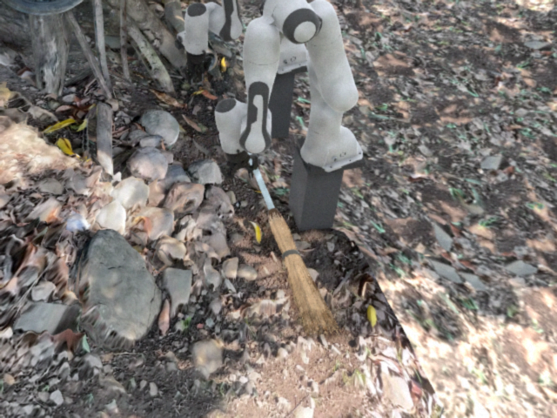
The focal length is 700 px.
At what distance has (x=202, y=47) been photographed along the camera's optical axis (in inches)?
103.03

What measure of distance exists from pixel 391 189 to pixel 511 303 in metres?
0.707

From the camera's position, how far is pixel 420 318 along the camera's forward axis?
2.535 m

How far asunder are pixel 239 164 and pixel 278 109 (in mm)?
651

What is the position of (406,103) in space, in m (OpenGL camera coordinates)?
(0.661, 0.545, -3.583)

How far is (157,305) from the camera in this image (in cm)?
224.8

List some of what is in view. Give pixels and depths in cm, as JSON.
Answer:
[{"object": "broom", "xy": [308, 306], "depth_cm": 235.6}, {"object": "large grey rock", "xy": [119, 317], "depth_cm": 209.9}, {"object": "log", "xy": [168, 89], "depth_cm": 302.9}]

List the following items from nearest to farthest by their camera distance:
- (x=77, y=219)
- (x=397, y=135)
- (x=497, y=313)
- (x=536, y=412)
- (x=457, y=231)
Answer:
(x=77, y=219)
(x=536, y=412)
(x=497, y=313)
(x=457, y=231)
(x=397, y=135)

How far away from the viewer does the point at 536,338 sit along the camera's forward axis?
2.673m

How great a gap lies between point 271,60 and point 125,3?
1.116 metres

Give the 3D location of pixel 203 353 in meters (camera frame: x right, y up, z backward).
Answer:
(-0.234, -0.448, -2.165)

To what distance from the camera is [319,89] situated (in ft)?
7.273

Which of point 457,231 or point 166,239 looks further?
point 457,231

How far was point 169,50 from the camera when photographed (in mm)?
3091

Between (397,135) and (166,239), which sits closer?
(166,239)

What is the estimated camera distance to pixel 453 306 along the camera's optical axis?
2.676 metres

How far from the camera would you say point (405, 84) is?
3.687 m

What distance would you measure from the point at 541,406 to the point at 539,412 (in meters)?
0.034
